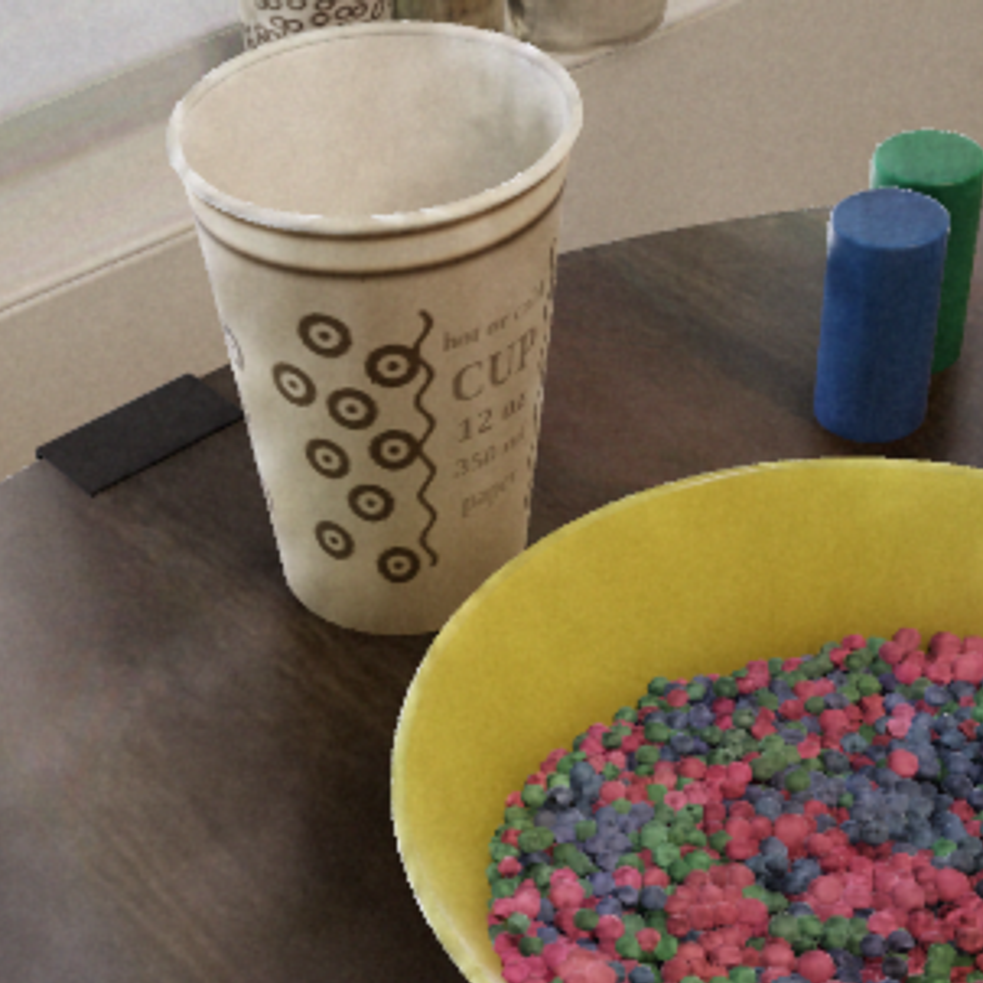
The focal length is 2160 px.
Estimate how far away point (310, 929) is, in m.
0.453
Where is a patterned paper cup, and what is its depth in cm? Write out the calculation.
Location: (401, 398)
Opposite edges: (309, 611), (388, 23)
Apparent size = sqrt((388 - 309)^2 + (611 - 23)^2) = 593 px
Physical size ≈ 13.9 cm
Depth = focal length * physical size / apparent size = 2160 * 13.9 / 593 = 50.6 cm
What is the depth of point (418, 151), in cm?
51.1
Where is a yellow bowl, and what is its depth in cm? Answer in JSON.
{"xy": [756, 594], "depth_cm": 45.5}
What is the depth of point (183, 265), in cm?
103.4
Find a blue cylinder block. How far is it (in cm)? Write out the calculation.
Location: (883, 343)
Opposite edges: (862, 442), (894, 188)
Apparent size = sqrt((894 - 862)^2 + (442 - 188)^2) = 256 px
Physical size ≈ 6.5 cm
Depth = focal length * physical size / apparent size = 2160 * 6.5 / 256 = 54.8 cm
